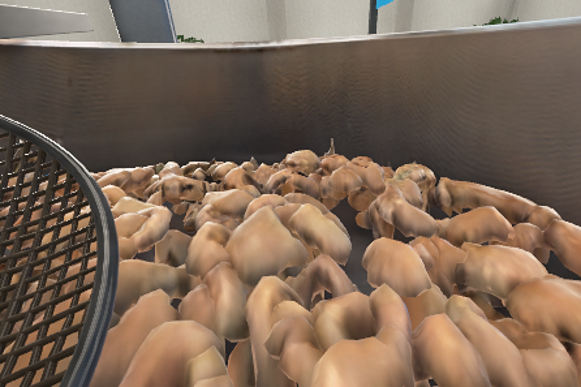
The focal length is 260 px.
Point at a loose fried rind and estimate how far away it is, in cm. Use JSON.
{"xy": [271, 252], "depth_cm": 11.6}
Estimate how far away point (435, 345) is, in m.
0.073
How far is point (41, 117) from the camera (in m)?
0.225
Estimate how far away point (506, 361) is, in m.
0.074
